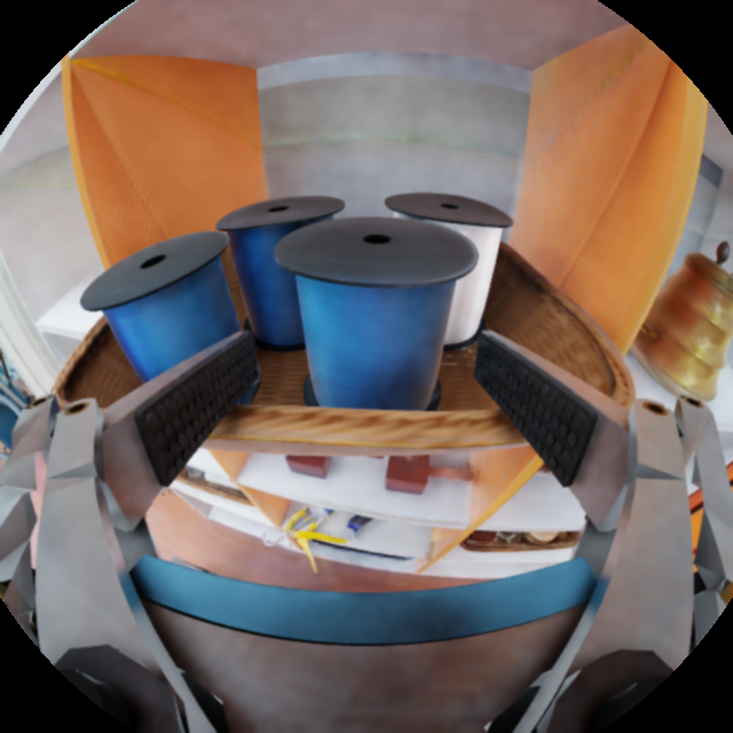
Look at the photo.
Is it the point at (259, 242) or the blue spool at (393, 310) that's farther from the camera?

The point at (259, 242) is deeper.

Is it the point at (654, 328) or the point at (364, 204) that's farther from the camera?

The point at (364, 204) is deeper.

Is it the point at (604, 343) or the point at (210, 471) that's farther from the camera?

The point at (210, 471) is deeper.

